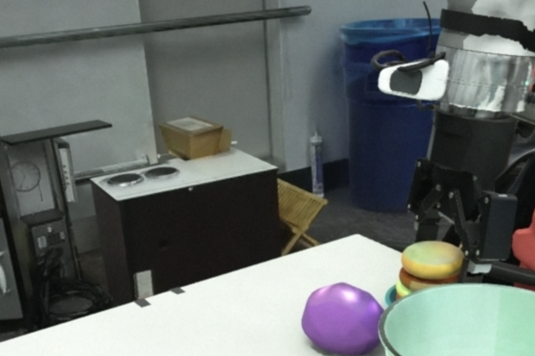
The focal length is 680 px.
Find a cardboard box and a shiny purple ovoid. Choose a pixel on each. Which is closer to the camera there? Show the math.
Cardboard box: at (191, 144), depth: about 255.1 cm
Shiny purple ovoid: at (328, 313), depth: about 60.8 cm
Comparison: 60.8 < 255.1
Closer to the camera: shiny purple ovoid
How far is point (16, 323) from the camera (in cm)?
234.6
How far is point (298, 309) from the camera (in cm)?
72.5
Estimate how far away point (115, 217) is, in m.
2.253
